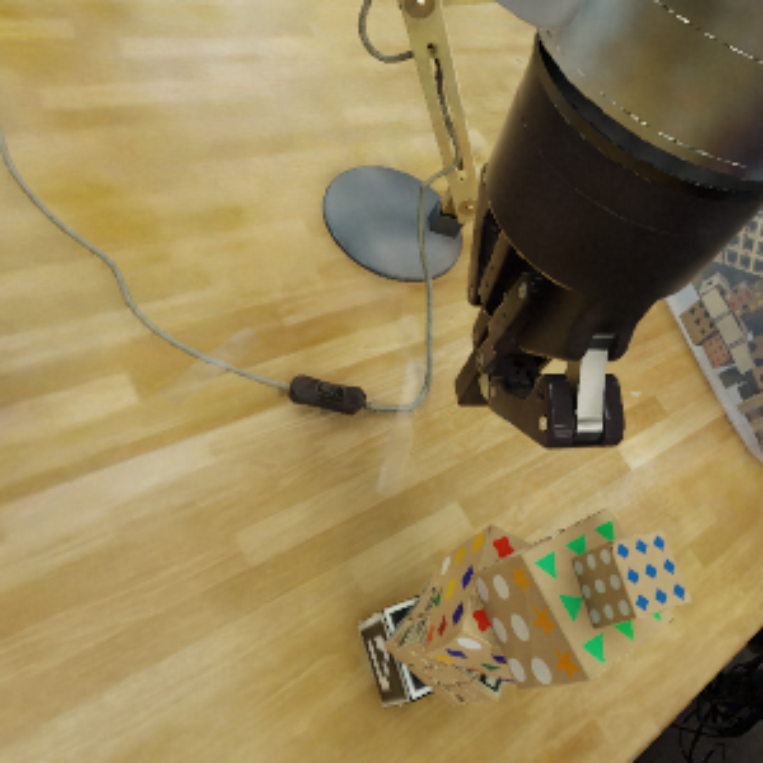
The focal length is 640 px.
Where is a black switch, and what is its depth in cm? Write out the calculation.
Pixel: (298, 387)
Opposite edges: (290, 387), (365, 403)
Apparent span = √((365 - 290)² + (403 - 387)²) = 77 px
True span ≈ 6.1 cm
Depth = focal length · true span / apparent span = 640 · 6.1 / 77 = 50.7 cm
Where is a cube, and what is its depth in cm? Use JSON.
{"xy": [456, 685], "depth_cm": 36.6}
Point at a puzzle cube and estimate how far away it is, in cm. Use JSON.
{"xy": [558, 647], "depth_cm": 26.4}
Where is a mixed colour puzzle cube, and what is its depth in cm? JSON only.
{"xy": [451, 616], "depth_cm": 31.9}
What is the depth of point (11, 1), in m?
0.604
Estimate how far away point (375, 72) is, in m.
0.768
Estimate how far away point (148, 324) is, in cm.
49.1
